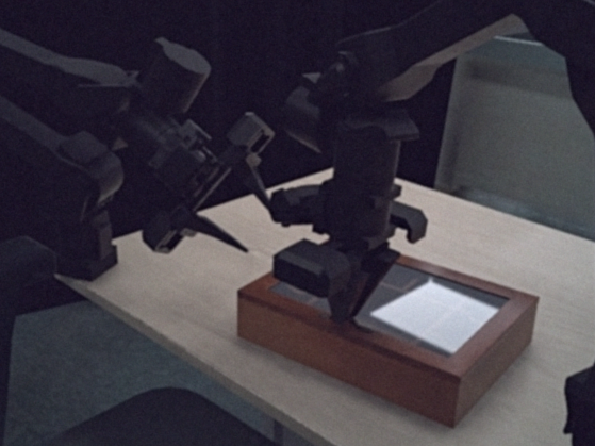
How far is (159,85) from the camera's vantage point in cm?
86.3

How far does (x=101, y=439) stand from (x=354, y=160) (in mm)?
486

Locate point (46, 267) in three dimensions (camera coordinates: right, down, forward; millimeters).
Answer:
(-280, 50, 889)

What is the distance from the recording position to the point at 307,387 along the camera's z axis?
0.795m

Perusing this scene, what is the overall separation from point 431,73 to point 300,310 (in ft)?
0.942

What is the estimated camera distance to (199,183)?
2.952 feet

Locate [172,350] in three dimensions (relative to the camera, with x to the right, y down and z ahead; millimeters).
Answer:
(-136, 139, 872)

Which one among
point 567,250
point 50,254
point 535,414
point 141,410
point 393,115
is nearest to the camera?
point 393,115

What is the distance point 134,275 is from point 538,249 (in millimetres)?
550

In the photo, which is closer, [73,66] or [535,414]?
[535,414]

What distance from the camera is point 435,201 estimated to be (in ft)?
4.174

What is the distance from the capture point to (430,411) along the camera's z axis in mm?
750

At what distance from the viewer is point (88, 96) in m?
0.879

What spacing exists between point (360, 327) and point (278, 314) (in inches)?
3.60

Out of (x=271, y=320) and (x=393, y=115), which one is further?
(x=271, y=320)

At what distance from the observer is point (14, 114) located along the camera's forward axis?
95.6 centimetres

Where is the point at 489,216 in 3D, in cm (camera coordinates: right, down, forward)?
(29.1, -1.0, 122.1)

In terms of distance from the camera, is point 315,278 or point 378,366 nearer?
point 315,278

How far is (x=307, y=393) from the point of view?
78.7 cm

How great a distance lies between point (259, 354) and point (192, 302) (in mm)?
138

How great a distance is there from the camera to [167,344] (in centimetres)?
87.6

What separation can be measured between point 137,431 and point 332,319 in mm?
315

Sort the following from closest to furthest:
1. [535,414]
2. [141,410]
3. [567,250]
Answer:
[535,414] → [141,410] → [567,250]
